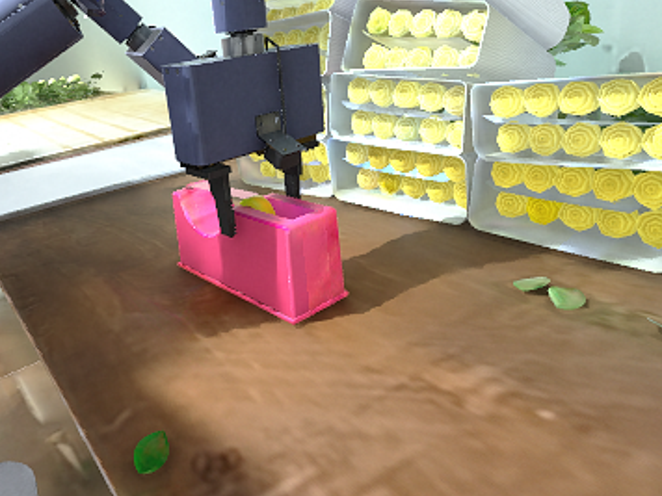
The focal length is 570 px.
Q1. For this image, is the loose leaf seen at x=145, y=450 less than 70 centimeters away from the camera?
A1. Yes

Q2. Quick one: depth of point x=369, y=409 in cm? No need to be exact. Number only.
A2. 40

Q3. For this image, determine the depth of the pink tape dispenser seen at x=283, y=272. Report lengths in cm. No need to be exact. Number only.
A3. 49

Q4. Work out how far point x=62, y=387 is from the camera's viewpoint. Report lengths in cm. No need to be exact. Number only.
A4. 44

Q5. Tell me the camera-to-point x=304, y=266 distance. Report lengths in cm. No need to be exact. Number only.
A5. 50

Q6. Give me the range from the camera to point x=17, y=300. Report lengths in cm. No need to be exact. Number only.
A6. 58

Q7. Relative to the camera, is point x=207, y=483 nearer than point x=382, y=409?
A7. Yes

